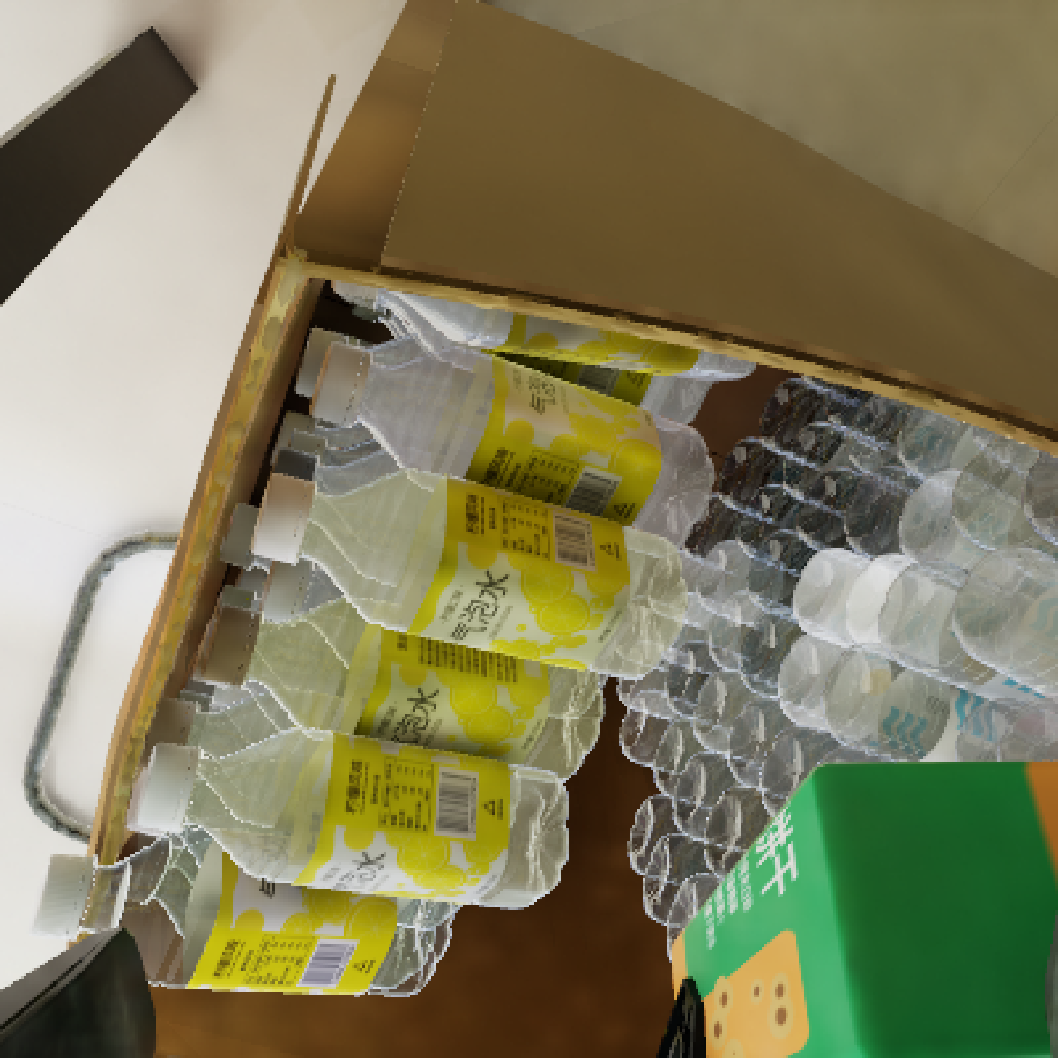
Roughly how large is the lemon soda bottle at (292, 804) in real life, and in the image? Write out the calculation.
Actual span ≈ 16.7 cm
Opposite edges: (143, 783), (568, 844)
Span in pixels = √((568 - 143)² + (844 - 783)²) = 429 px
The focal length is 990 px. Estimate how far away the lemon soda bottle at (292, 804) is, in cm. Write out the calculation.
Depth = focal length · actual span / span in pixels = 990 · 16.7 / 429 = 38.5 cm
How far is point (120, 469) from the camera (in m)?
0.82
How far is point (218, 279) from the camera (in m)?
0.73
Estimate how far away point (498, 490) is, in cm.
39.7
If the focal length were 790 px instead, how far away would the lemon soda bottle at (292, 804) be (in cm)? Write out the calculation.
Depth = focal length · actual span / span in pixels = 790 · 16.7 / 429 = 30.8 cm
